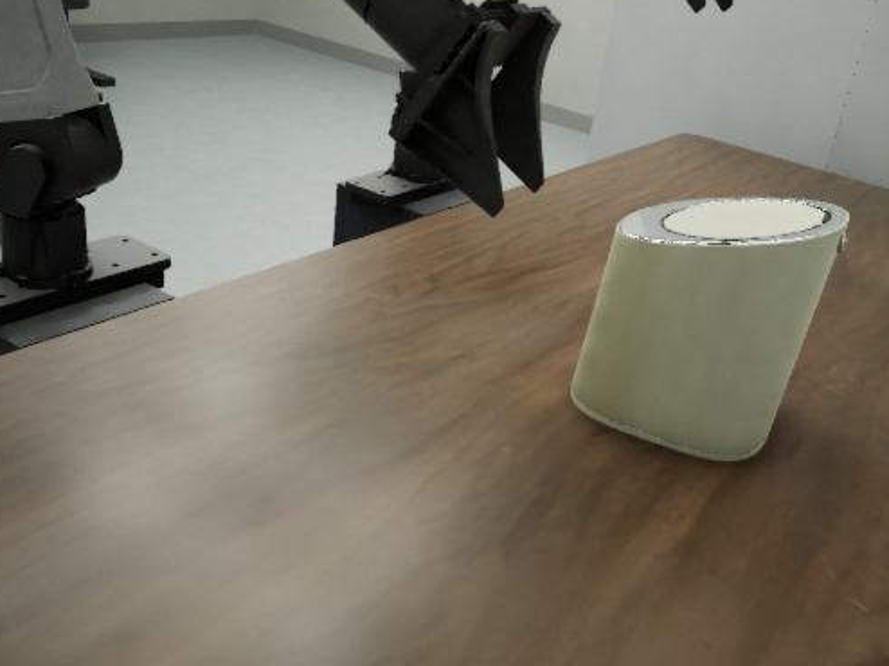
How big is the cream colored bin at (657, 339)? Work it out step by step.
True span ≈ 17.1 cm
Edges: (663, 438), (743, 198)
Span in pixels = √((743 - 663)² + (438 - 198)²) = 253 px
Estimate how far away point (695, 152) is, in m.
1.338
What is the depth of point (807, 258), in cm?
53.4
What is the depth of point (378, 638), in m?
0.402
